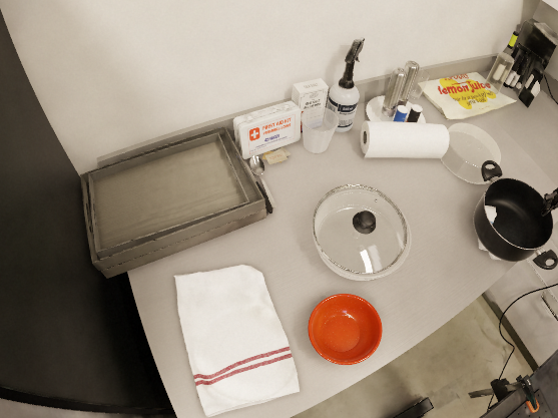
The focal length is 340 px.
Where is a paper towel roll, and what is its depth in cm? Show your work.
Position in the image: (408, 134)
Endpoints: (405, 122), (405, 157)
Apparent size = 157 - 122 = 35 px
True size ≈ 11.2 cm
Distance from the camera = focal length · true size / apparent size = 340 · 11.2 / 35 = 108.8 cm
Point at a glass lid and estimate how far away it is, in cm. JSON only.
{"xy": [367, 229], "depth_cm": 78.7}
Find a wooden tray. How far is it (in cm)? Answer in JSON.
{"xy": [243, 171], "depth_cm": 93.0}
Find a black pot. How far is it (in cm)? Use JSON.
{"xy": [525, 220], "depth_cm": 90.1}
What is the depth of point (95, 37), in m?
0.622
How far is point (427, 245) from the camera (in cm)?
87.5
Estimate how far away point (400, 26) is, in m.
1.049
